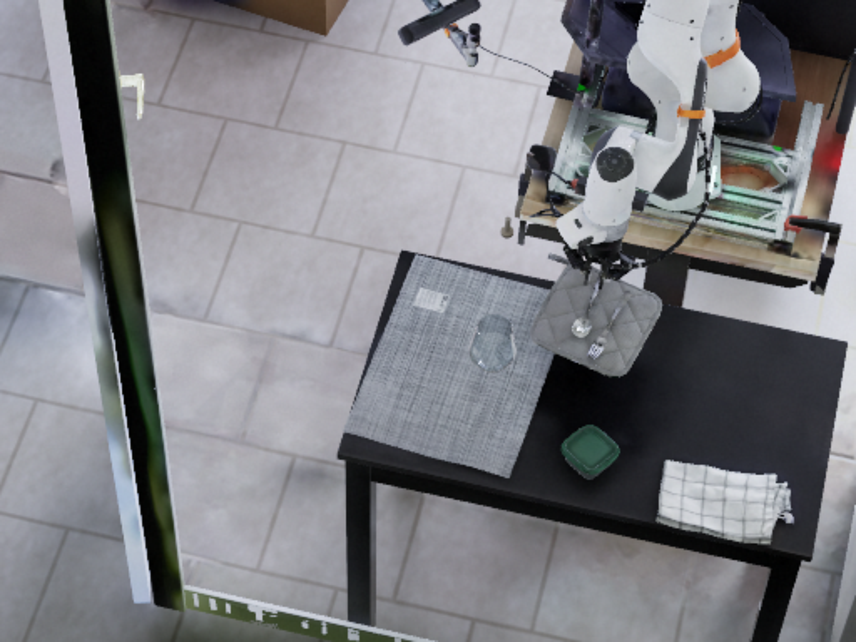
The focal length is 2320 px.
How far is the white checked towel at (718, 510) to the clear stemless glass at (500, 346) in centimetres? Number only. -> 51
20 cm of clearance, enough for the clear stemless glass at (500, 346)? (Y/N) -> Y
The white checked towel is how far from the camera in centimetres? Number only. -> 428
